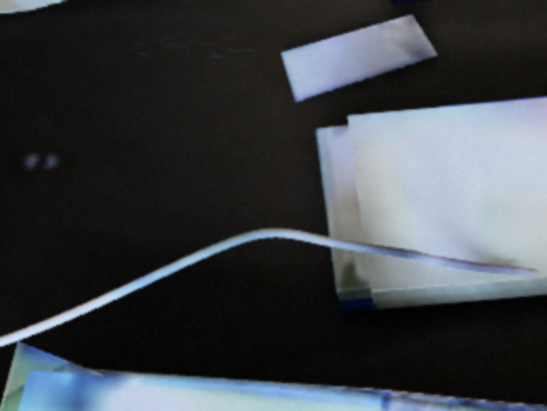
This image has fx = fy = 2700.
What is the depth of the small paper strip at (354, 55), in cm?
120.8
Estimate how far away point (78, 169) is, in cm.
120.3
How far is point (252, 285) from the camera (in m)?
1.180
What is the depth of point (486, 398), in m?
1.156
